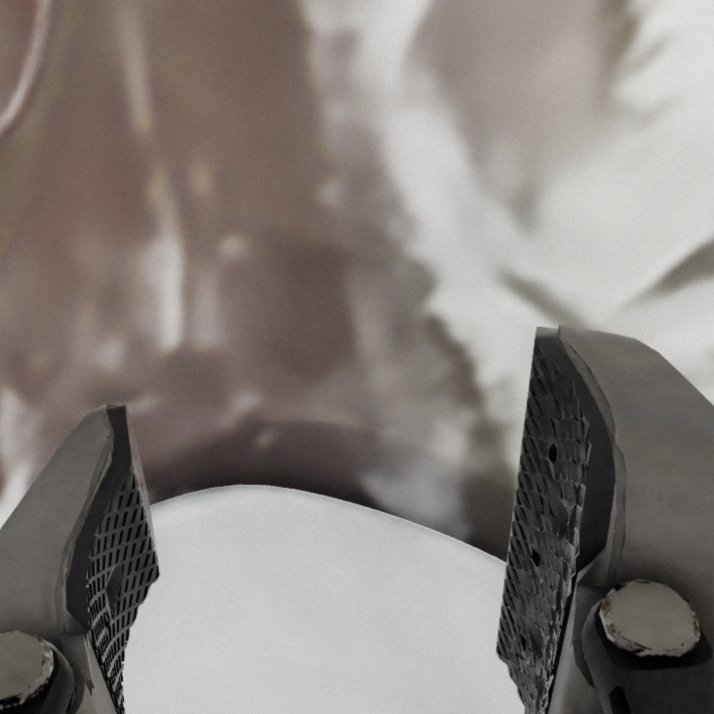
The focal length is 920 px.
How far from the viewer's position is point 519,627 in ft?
0.407

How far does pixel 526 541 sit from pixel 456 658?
0.080 meters

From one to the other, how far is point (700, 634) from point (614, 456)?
0.017 metres

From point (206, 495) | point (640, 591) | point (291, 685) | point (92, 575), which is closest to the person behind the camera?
point (640, 591)

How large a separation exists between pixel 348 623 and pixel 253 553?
0.090 feet

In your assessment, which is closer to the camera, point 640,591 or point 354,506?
point 640,591

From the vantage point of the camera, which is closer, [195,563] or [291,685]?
[195,563]

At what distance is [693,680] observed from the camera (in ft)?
0.233

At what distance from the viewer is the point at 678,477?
0.084 metres

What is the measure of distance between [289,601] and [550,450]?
3.63 inches

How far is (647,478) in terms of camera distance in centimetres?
8.4

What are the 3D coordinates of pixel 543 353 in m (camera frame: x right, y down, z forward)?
(0.020, 0.000, 0.097)

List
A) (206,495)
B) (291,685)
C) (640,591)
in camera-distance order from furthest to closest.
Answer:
(291,685)
(206,495)
(640,591)

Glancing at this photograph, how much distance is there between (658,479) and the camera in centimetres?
8.4

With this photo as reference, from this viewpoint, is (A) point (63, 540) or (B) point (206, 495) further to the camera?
(B) point (206, 495)

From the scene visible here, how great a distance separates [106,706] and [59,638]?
0.010 m

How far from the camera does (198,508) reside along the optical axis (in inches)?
6.22

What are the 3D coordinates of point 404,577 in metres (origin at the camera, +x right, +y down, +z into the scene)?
(0.009, 0.041, 0.171)

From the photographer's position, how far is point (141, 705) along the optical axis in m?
0.192

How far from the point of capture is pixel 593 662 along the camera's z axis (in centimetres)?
7.7

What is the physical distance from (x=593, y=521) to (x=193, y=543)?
0.098 metres

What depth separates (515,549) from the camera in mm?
119

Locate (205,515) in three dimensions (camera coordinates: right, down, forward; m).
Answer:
(-0.027, 0.028, 0.160)
